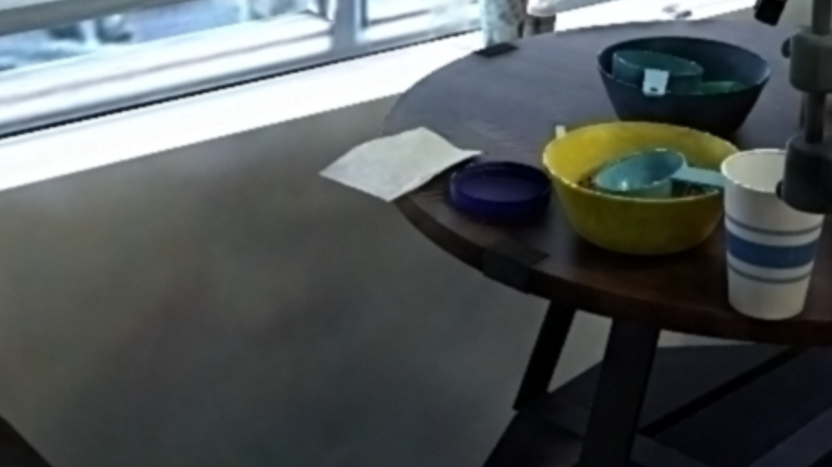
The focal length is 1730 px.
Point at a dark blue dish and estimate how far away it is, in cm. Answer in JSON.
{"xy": [507, 182], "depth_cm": 158.8}
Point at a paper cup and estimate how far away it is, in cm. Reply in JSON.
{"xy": [778, 291], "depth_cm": 134.3}
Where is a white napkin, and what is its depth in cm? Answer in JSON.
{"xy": [398, 166], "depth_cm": 160.5}
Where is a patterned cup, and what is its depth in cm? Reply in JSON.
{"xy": [507, 11], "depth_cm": 245.1}
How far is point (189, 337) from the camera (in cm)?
226.6
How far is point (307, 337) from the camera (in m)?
2.396
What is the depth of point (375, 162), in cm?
162.3
